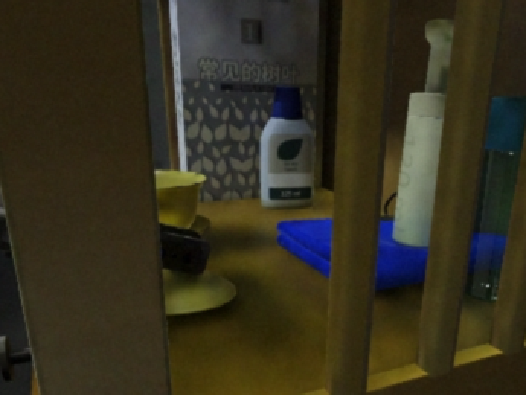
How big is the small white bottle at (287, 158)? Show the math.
True span ≈ 10.2 cm
Opposite edges: (287, 118), (287, 208)
Span in the image = 208 - 118 = 90 px
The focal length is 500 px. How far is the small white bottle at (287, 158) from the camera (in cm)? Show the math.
Distance from the camera = focal length * true span / span in the image = 500 * 10.2 / 90 = 56.7 cm
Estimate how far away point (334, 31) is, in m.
0.64
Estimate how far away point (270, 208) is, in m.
0.58
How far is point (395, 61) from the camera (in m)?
0.54
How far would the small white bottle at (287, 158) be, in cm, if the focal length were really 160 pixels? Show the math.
Distance from the camera = focal length * true span / span in the image = 160 * 10.2 / 90 = 18.1 cm
